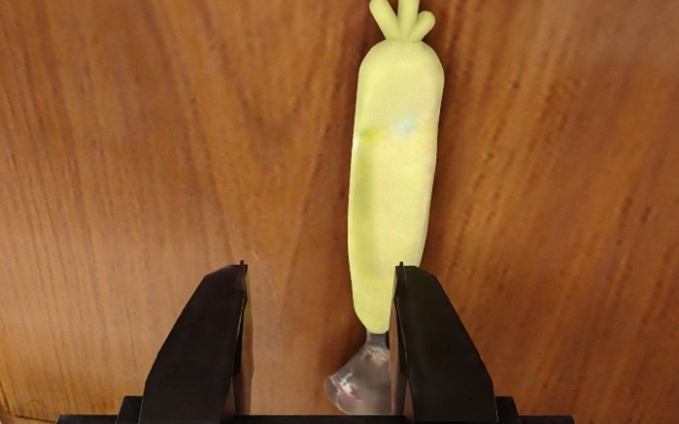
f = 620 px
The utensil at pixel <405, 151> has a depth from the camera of 0.149 metres.
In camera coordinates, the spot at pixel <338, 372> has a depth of 0.200 metres.
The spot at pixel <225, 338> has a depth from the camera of 0.125 metres.
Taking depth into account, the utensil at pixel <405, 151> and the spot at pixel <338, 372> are 0.085 metres apart.
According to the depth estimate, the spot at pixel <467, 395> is 0.114 metres from the camera.
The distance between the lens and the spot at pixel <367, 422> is 0.119 metres.
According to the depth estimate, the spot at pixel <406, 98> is 0.141 metres from the camera.
